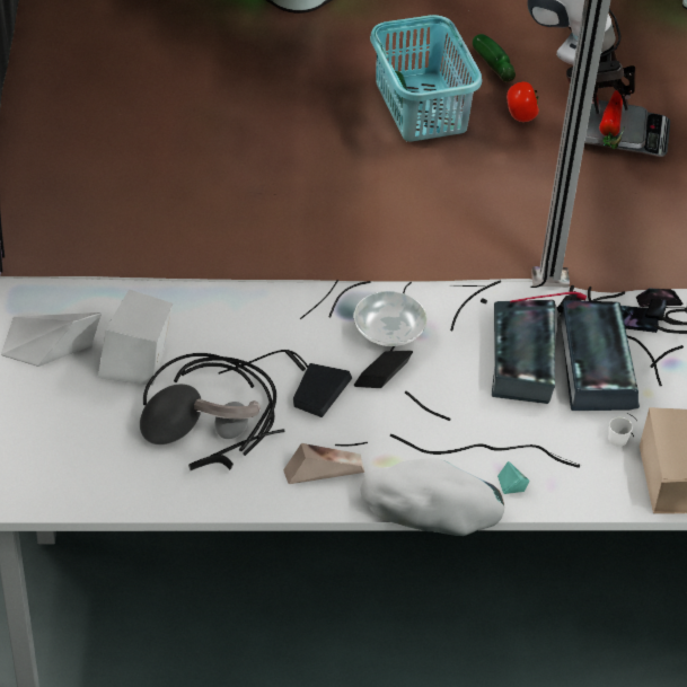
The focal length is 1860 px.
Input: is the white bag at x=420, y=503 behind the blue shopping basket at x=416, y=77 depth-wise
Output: No.
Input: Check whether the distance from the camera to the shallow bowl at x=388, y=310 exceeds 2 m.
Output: Yes.
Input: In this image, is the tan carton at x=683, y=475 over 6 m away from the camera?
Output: No.
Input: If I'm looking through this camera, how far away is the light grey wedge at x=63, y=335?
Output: 3.7 m.
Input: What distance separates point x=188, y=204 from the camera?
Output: 4.0 m.
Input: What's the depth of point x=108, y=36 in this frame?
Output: 4.4 m.
